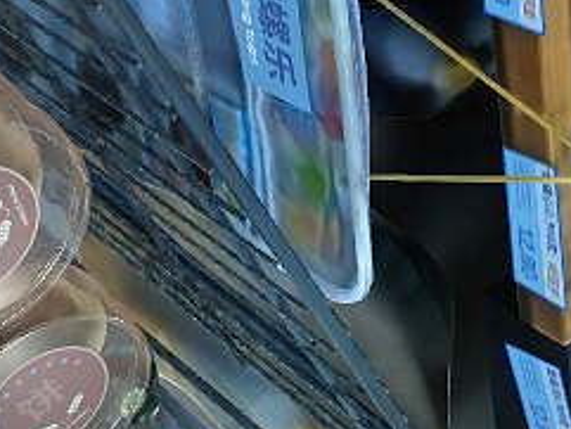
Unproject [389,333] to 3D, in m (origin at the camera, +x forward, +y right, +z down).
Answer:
(0.857, 0.063, 0.072)

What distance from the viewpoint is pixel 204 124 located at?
0.614 m

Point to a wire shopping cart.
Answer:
(280, 340)

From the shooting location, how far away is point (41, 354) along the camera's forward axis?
2.103 ft

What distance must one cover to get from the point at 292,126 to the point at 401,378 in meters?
0.217

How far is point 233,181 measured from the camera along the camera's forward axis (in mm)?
630

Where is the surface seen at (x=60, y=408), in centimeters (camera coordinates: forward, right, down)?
(67.0, -10.6, 9.1)

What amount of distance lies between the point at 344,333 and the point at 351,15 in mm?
154

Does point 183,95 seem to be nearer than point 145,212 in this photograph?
Yes

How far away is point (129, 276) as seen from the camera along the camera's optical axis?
48.87 inches

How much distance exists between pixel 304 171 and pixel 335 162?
0.034 meters

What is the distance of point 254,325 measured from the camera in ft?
2.582

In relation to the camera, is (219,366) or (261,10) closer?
(261,10)

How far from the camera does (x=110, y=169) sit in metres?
0.782

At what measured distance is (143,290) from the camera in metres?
1.239

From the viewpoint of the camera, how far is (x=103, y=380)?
67.8 centimetres

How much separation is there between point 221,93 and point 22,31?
131mm

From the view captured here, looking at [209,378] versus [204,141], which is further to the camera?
[209,378]
